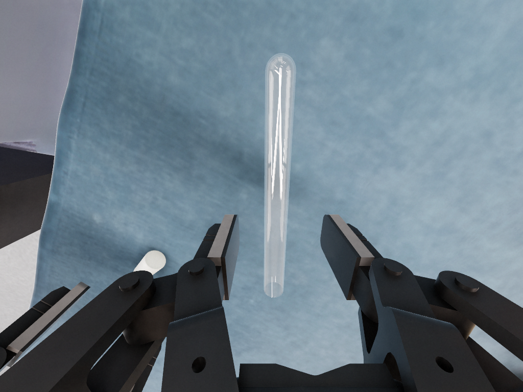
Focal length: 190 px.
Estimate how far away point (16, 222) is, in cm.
32.1
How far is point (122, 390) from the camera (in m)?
0.05
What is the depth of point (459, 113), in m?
0.14
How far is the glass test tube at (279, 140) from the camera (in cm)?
14.9
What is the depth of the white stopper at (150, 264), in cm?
17.1
